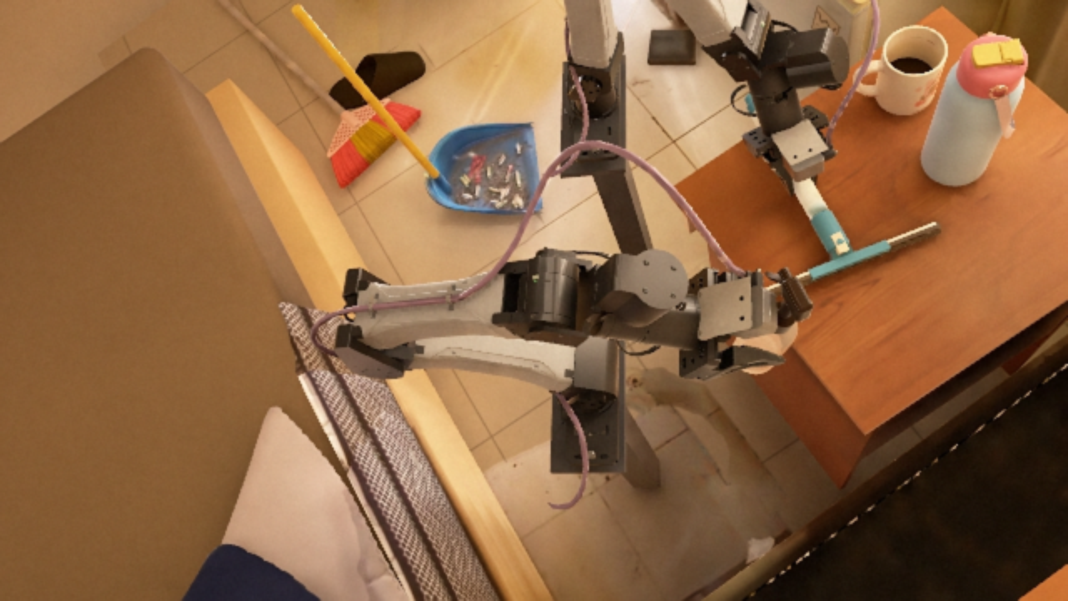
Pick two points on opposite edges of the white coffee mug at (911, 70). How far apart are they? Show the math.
Physical span ≈ 9.3 cm
Edge pixels: (881, 54), (937, 85)
Span in the image = √((937 − 881)² + (85 − 54)²) = 64 px
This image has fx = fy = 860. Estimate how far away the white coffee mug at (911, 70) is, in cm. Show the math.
Distance = focal length × physical span ÷ span in the image = 860 × 9.3 ÷ 64 = 125.0 cm
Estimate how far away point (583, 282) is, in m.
0.838
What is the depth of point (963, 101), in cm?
101.0
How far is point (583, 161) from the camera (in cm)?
130.1
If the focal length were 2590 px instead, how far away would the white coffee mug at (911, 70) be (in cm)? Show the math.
Distance = focal length × physical span ÷ span in the image = 2590 × 9.3 ÷ 64 = 376.4 cm
